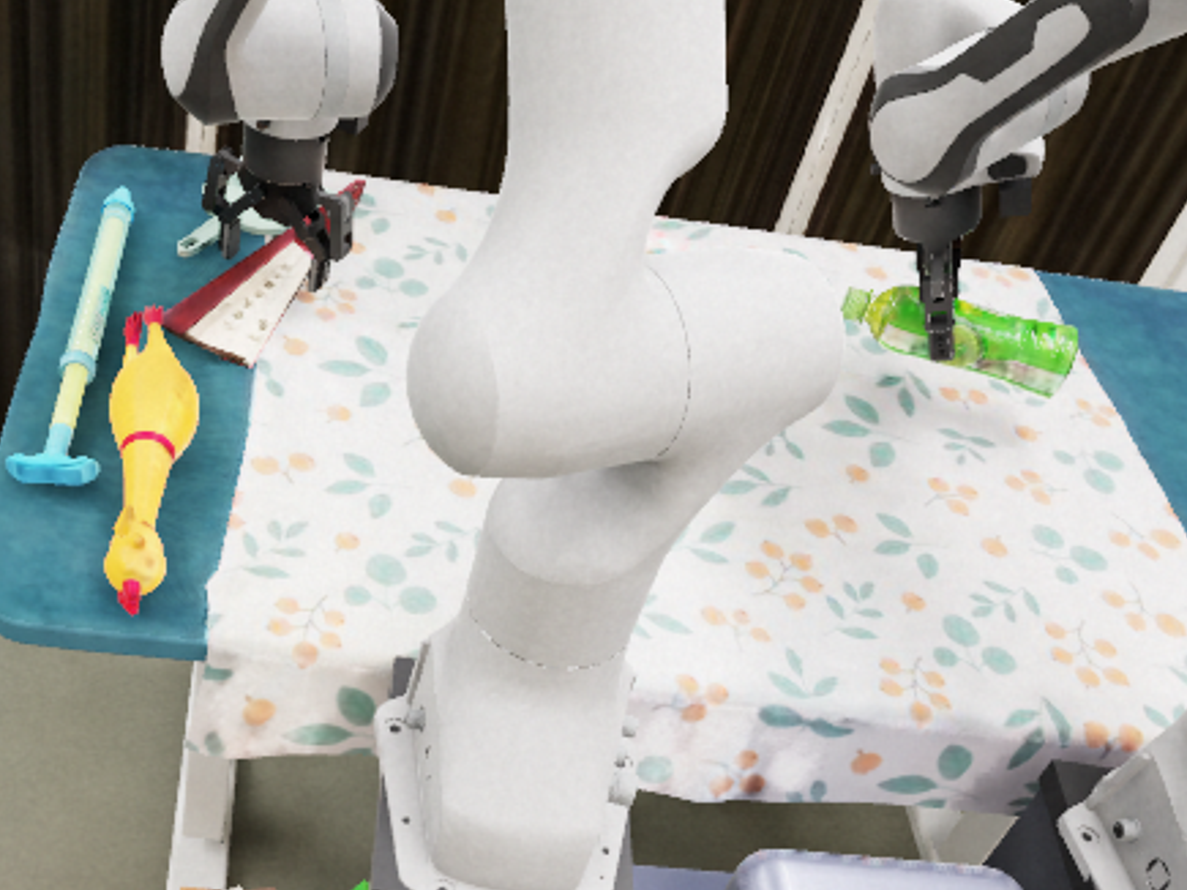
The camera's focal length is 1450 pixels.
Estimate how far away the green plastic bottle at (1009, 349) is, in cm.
127.0
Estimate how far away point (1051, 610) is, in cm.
124.5
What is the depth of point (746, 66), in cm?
199.8
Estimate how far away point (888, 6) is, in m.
1.187
